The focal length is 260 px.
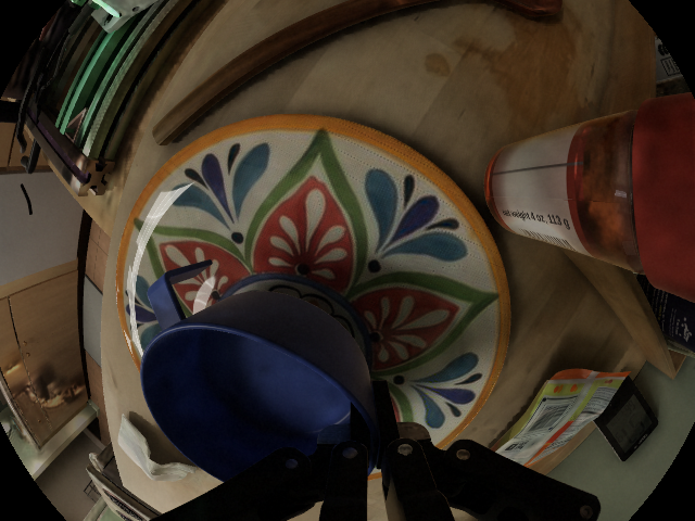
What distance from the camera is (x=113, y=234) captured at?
0.146m

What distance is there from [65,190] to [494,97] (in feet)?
5.704

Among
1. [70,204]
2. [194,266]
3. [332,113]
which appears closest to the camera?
[194,266]

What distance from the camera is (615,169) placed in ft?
0.130

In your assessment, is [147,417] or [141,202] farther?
[147,417]

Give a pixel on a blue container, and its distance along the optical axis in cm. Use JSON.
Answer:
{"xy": [264, 384], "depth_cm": 13.2}

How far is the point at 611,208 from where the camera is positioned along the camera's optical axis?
0.044 metres

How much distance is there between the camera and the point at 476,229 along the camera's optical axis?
11.6cm

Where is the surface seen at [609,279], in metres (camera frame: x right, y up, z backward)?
(0.155, -0.011, -0.100)

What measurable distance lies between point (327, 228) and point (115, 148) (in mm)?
261

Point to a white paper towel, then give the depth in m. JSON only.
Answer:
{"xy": [136, 447], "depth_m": 0.191}

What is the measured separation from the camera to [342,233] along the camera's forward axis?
0.130 m

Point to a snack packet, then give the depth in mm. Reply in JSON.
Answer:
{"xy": [525, 442], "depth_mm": 137}

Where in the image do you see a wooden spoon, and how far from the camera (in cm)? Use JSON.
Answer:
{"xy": [344, 10], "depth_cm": 9.7}

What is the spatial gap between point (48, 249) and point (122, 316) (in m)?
1.649

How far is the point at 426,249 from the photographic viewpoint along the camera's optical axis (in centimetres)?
12.4

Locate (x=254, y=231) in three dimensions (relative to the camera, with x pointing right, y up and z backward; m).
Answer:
(-0.049, 0.015, -0.133)

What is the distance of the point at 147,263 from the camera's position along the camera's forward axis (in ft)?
0.435

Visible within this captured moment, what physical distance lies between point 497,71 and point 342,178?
120 mm

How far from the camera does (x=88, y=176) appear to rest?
16.2 cm

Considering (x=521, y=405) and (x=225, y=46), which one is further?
(x=521, y=405)
